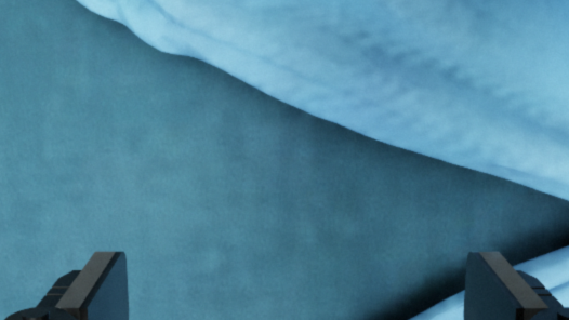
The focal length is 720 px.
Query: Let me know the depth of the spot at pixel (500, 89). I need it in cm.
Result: 27.7 cm
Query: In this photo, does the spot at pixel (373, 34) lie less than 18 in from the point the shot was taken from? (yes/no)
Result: yes
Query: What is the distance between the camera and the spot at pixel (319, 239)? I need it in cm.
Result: 31.3 cm
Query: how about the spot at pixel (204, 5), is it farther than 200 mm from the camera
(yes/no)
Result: yes
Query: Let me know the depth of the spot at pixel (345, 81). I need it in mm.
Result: 262 mm
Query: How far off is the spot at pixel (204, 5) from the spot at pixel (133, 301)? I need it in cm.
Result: 13.9 cm
